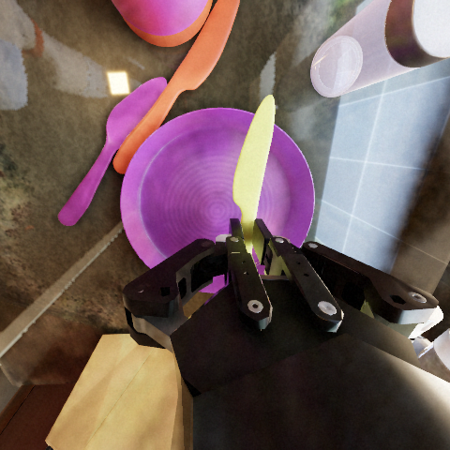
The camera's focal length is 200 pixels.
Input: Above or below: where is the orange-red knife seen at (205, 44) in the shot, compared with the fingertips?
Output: In the shot, the orange-red knife seen at (205, 44) is above the fingertips.
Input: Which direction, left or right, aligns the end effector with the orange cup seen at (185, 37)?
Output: It's left for the orange cup seen at (185, 37).
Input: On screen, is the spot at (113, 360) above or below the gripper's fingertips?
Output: In the 2D image, the spot at (113, 360) is below the gripper's fingertips.
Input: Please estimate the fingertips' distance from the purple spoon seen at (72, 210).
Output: My estimate: 6.9 inches.
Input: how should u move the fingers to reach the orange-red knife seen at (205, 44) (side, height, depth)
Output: It's 1.3 inches to the left, 5.4 inches up and 1.9 inches forward.
